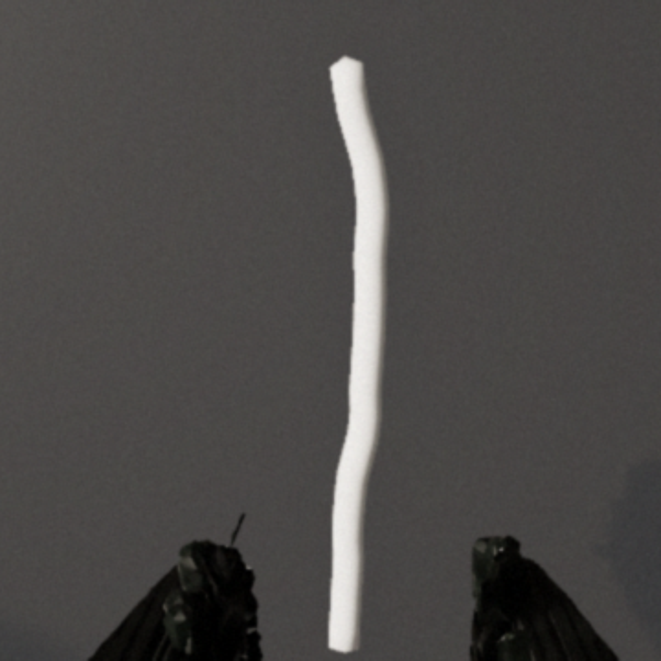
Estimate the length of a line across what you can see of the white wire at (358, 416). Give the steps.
True size ~ 5.5 cm
Edges: (358, 645), (360, 62)
Apparent size = sqrt((360 - 358)**2 + (645 - 62)**2) = 583 px
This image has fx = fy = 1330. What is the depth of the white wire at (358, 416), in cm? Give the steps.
Distance from the camera = focal length * true size / apparent size = 1330 * 5.5 / 583 = 12.5 cm
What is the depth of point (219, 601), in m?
0.086
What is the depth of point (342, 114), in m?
0.117
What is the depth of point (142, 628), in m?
0.082
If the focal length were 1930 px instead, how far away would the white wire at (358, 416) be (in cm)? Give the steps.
Distance from the camera = focal length * true size / apparent size = 1930 * 5.5 / 583 = 18.2 cm
